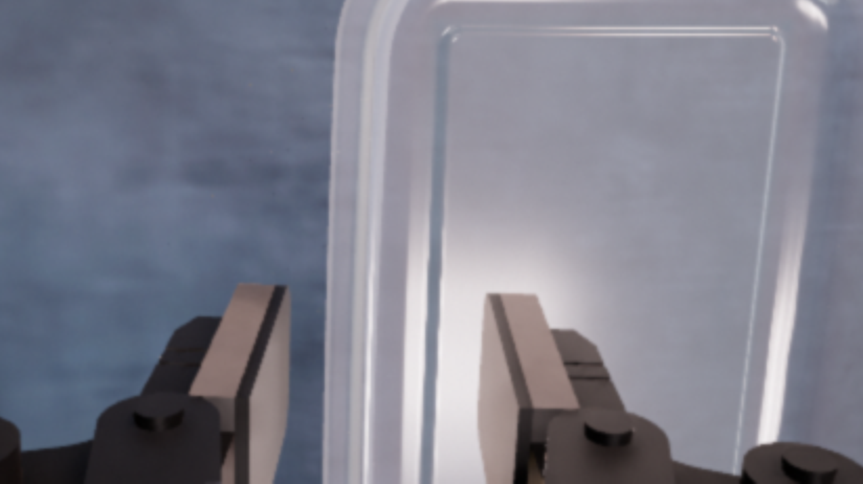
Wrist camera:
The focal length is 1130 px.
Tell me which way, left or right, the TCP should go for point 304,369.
Left.
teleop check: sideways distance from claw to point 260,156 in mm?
21 mm left.
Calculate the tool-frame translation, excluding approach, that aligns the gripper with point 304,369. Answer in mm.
15 mm left / 20 mm down.
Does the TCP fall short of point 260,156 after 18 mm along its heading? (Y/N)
Y.
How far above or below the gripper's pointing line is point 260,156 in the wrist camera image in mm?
19 mm up.
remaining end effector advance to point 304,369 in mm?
About 45 mm.
